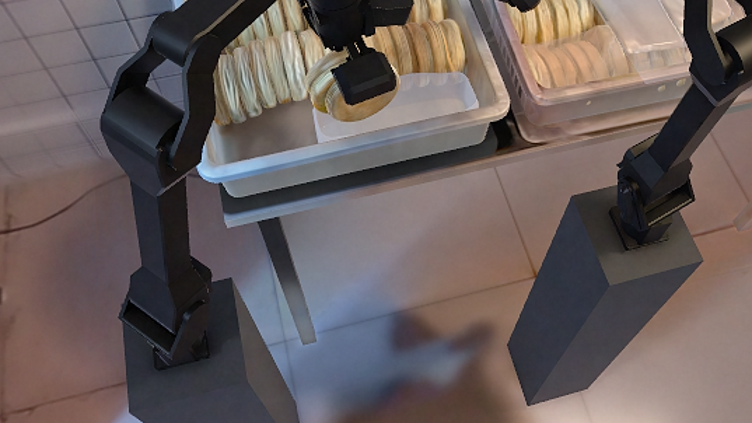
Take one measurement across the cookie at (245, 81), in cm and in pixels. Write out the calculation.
True size ≈ 9.9 cm
Edges: (238, 47), (254, 116)
Apparent size = √((254 − 238)² + (116 − 47)²) = 71 px
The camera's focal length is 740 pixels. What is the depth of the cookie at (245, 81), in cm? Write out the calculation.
Distance from the camera = focal length × true size ÷ apparent size = 740 × 9.9 ÷ 71 = 103.2 cm
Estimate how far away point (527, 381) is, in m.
1.55
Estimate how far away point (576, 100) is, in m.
1.02
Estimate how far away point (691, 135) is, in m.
0.80
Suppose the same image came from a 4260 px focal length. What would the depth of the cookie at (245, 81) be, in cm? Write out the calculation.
Distance from the camera = focal length × true size ÷ apparent size = 4260 × 9.9 ÷ 71 = 594.0 cm
